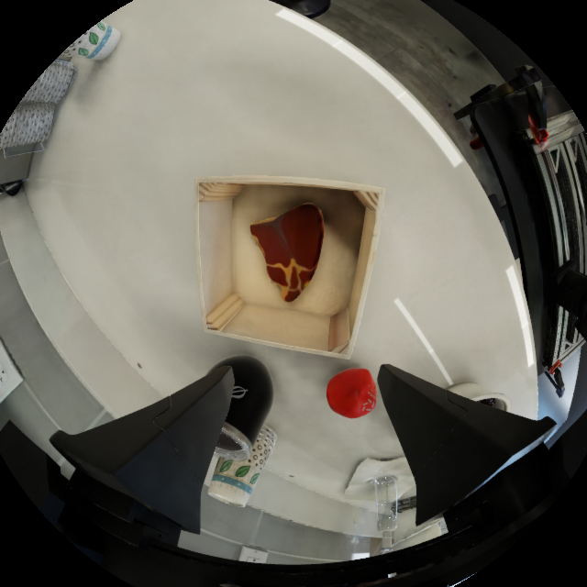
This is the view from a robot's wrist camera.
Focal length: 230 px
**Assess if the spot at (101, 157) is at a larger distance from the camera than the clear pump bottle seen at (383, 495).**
No.

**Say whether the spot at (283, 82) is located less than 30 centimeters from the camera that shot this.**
Yes.

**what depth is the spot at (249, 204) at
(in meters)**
0.202 meters.

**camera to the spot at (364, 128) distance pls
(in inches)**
6.2 inches.

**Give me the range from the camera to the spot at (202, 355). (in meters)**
0.304 meters.

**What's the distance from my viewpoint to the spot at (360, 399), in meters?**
0.218 meters.

